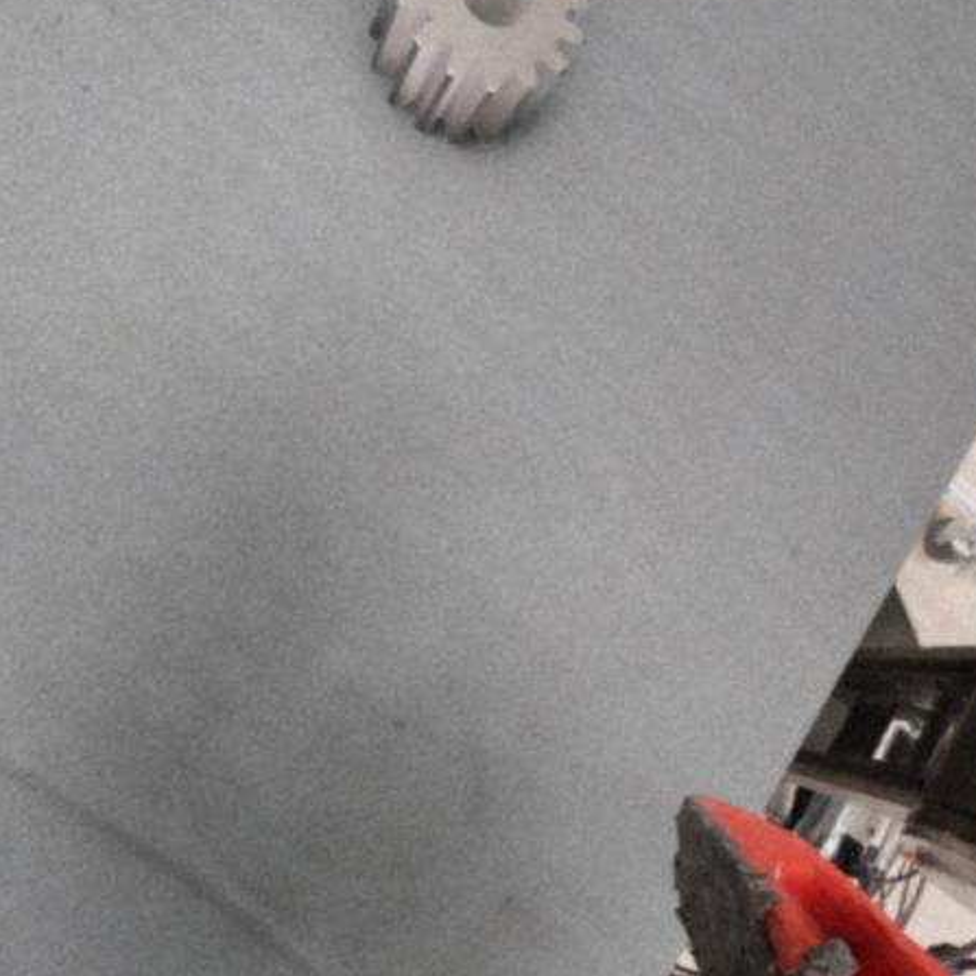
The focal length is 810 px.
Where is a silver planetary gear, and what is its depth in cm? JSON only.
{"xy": [470, 31], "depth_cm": 16.4}
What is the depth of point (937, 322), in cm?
22.3
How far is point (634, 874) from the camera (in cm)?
18.8
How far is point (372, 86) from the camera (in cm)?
18.5
